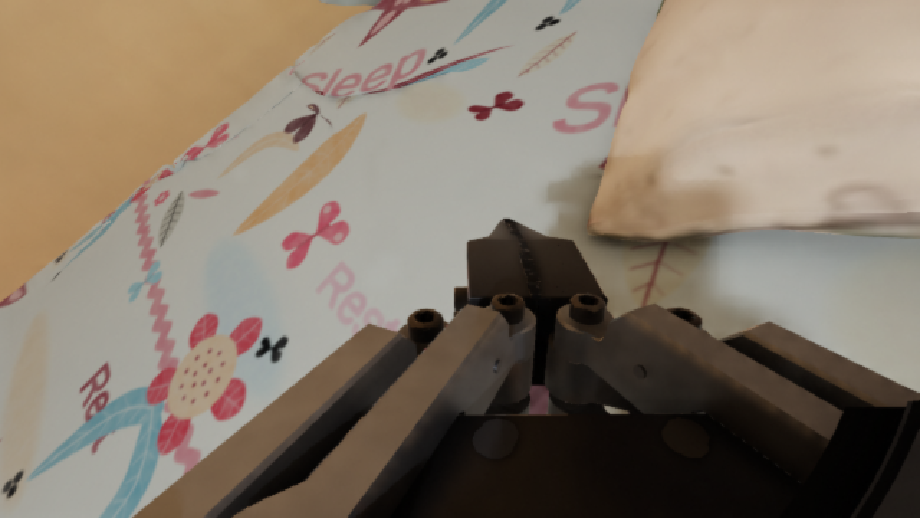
The side of the gripper that point x=801, y=225 is on is the right.
The side of the gripper that point x=597, y=182 is on is the right.
The side of the gripper that point x=314, y=311 is on is the left.
